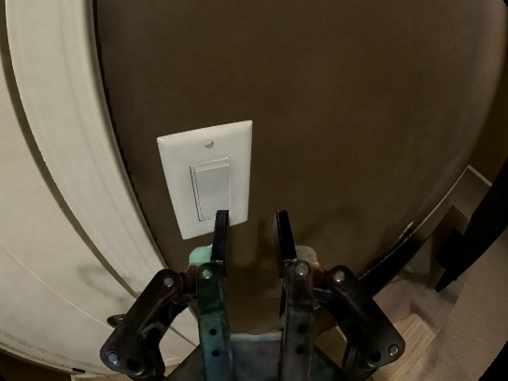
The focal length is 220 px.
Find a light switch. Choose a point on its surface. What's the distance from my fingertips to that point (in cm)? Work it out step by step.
Where the fingertips would meet: pixel (251, 218), depth ≈ 13.6 cm
Light switch: pixel (217, 176), depth ≈ 17.2 cm
Forward = object depth − fingertip depth = 17.2 − 13.6 = 3.6 cm
Right of the fingertips ≈ -2.6 cm
Down from the fingertips ≈ -2.6 cm
Distance = √(forward² + right² + down²) = √(3.6² + (-2.6)² + (-2.6)²) = 5.1 cm
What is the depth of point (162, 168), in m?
0.160
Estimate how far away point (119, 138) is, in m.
0.131
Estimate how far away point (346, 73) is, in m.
0.178
